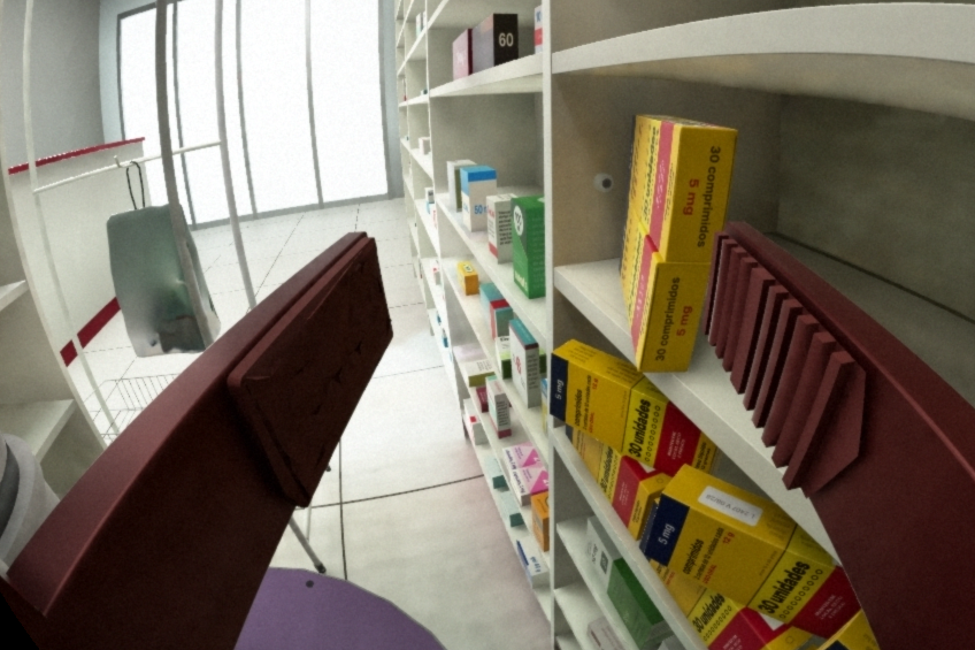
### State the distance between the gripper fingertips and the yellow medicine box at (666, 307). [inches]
4.2 in.

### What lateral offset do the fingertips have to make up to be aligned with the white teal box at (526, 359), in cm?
Left 2.1 cm.

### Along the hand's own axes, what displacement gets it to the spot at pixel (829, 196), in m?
Right 0.235 m, down 0.037 m and forward 0.237 m.

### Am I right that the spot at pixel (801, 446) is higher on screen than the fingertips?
No.

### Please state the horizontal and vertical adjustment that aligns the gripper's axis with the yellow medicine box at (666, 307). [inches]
Right 1.9 in and down 1.9 in.

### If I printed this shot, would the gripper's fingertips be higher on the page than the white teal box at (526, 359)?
Yes.

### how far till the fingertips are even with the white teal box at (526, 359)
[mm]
305 mm.

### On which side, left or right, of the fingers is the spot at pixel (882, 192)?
Right.

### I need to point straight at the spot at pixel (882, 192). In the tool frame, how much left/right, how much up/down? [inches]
Right 9.9 in and down 0.8 in.

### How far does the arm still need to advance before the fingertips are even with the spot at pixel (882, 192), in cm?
19.0 cm.

